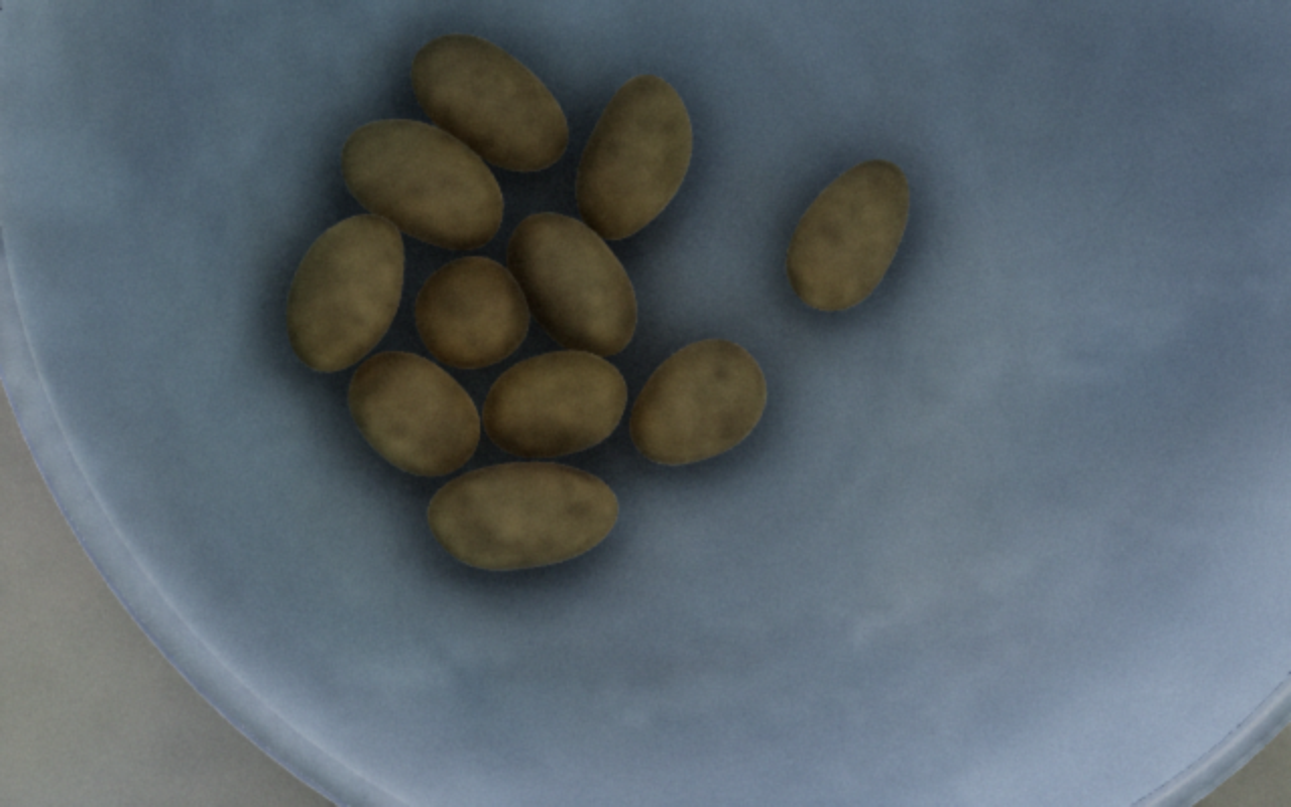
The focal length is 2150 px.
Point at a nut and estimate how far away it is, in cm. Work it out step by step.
Location: (452, 196)
Endpoints: (349, 135), (497, 228)
Size in pixels = sqrt((497 - 349)^2 + (228 - 135)^2) = 175 px
Actual size ≈ 2.1 cm
Distance from the camera = focal length * actual size / size in pixels = 2150 * 2.1 / 175 = 25.8 cm
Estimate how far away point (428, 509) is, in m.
0.252
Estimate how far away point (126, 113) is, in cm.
23.2
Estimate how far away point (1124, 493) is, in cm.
25.2
